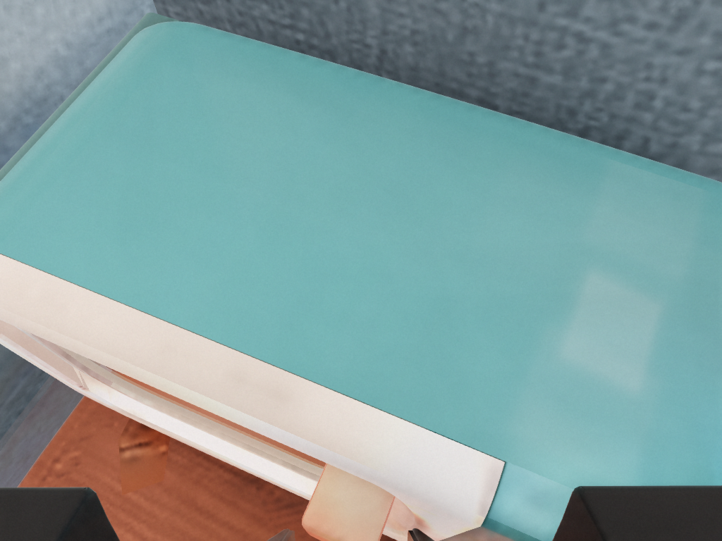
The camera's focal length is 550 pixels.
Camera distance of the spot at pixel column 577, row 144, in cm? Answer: 14.0 cm
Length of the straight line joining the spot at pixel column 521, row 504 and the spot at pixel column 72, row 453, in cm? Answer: 22.3 cm
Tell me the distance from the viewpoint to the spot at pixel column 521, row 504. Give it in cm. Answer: 10.1 cm
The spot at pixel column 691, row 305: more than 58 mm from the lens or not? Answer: yes
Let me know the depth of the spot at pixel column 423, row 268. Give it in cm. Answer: 12.3 cm
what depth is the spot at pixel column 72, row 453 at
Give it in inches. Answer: 9.9 in
